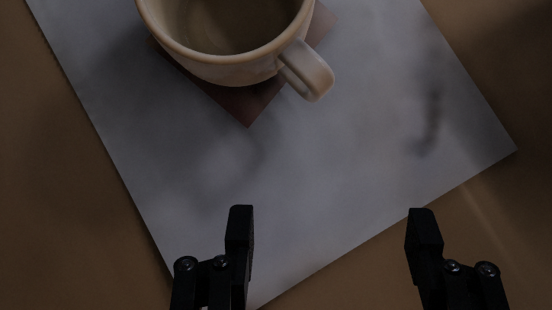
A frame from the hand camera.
- Would the hand remain short of the point at (158, 213) following a 20 centimeters forward move along its axis? Return JSON.
- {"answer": false}
- How far should the hand move laterally to line up with the point at (304, 144)? Give it in cm. Return JSON. Count right as positive.
- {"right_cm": -0.7}
- Looking down the gripper's axis, how far ahead of the tips is the point at (139, 174)? Give it in cm. Return JSON.
- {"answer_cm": 11.1}
- How far in the gripper's pointing direction does the point at (304, 144) lie beyond the fingertips? Give it in cm. Return JSON.
- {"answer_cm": 12.4}
- Should the hand be moved left or right to match up with the point at (139, 174)? Return JSON.
- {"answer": "left"}
